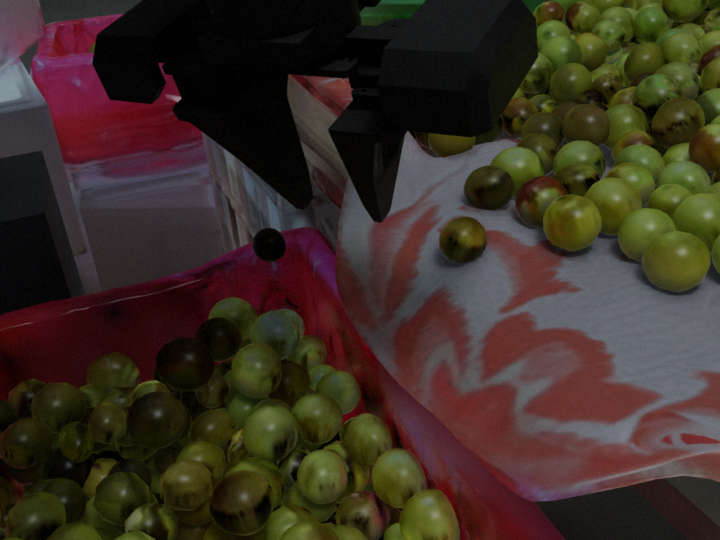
Of the spot at (7, 361) and the round fruit at (465, 243), is the latter farther from the camera?
no

which one is more distant the spot at (142, 58) or the spot at (359, 388)
the spot at (359, 388)

Depth estimate for the spot at (287, 241), please. Report lengths in millimeters.
559 millimeters

what depth is the spot at (274, 85) at
Report lengths in millimeters.
353 millimeters

If I'm looking through this camera, how far away is the spot at (472, 144), in millimeters?
562 millimeters

Find the distance between the spot at (438, 131) and the camera. Report lengths in millimeters.
273 millimeters

I'm wondering how far the round fruit at (465, 243) is from the spot at (287, 241). Report lengths in millimeters.
174 millimeters

